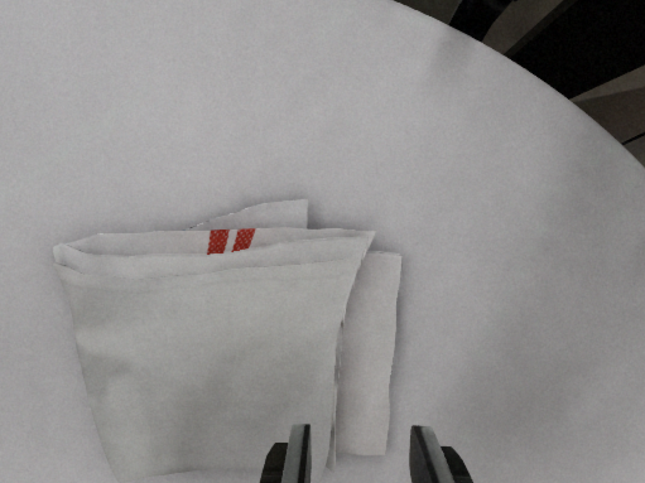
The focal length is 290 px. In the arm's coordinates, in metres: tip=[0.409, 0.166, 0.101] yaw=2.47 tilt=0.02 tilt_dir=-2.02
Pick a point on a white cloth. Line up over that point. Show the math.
White cloth: at (263, 325)
Spot straight below the gripper: (348, 349)
Offset right in the picture ≈ -0.047 m
Offset up in the picture ≈ 0.022 m
Picture right, in the arm's axes = (cos(yaw), sin(yaw)) = (cos(2.47), sin(2.47)) = (-0.783, 0.622)
Picture up, in the arm's axes = (-sin(yaw), cos(yaw)) = (-0.622, -0.783)
Move = offset right · picture right + offset up · picture up = -0.047 · (-0.783, 0.622) + 0.022 · (-0.622, -0.783) = (0.023, -0.046) m
New position = tip + move = (0.409, 0.166) + (0.023, -0.046) = (0.432, 0.120) m
Length of the move = √(0.023² + (-0.046)²) = 0.051 m
Lined up before the move (within 0.02 m)? 0.051 ≥ 0.02, so no
